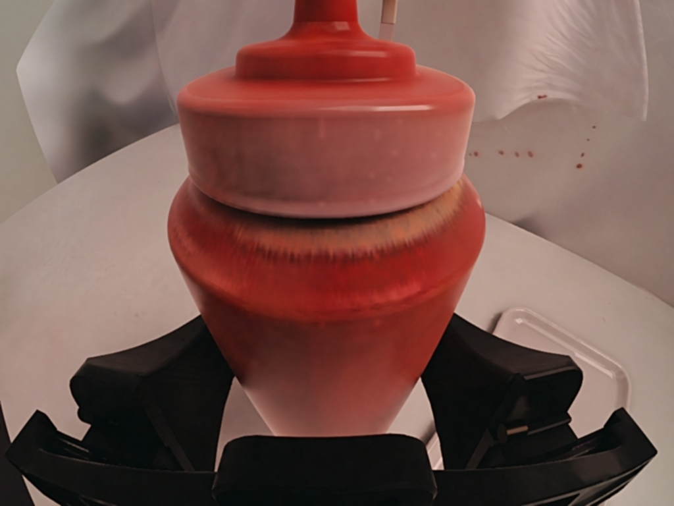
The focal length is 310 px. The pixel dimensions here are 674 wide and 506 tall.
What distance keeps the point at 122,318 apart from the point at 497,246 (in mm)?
505

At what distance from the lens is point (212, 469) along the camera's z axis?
7.2 centimetres

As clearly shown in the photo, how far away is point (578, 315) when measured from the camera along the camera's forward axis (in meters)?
0.30

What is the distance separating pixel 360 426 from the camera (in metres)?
0.08

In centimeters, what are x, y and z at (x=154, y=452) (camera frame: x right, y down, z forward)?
(-4.1, 4.5, 5.0)

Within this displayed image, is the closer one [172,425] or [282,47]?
[282,47]

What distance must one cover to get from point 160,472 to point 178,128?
0.99 metres

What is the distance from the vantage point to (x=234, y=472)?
2.1cm

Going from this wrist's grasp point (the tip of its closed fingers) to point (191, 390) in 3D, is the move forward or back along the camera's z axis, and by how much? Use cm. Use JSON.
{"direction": "back", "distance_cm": 5.1}

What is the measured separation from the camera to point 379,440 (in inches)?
0.98

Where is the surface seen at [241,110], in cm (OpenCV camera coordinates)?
(-1.1, -1.6, 3.1)

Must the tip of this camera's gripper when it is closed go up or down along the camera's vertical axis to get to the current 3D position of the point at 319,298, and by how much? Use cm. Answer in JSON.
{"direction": "up", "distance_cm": 2.0}

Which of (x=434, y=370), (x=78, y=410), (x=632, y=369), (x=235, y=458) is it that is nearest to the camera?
(x=235, y=458)

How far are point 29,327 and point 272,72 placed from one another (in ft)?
1.61

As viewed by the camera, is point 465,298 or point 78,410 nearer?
point 78,410

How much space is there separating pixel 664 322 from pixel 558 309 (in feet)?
0.80

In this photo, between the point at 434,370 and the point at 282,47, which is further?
the point at 434,370

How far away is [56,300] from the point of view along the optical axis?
0.30m

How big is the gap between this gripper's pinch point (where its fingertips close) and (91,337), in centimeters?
33.1

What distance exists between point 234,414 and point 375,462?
0.26 m

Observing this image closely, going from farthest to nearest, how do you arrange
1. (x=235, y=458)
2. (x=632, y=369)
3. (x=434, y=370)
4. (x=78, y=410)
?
(x=632, y=369) → (x=434, y=370) → (x=78, y=410) → (x=235, y=458)

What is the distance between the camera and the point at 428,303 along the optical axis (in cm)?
4.4

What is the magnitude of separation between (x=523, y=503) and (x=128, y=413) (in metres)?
0.07

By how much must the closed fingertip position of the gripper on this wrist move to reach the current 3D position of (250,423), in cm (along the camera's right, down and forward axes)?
(-6.9, 11.8, 10.4)

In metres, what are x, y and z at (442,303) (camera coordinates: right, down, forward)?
(0.017, 0.008, 0.048)

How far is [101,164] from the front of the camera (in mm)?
644

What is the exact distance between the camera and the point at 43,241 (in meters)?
0.40
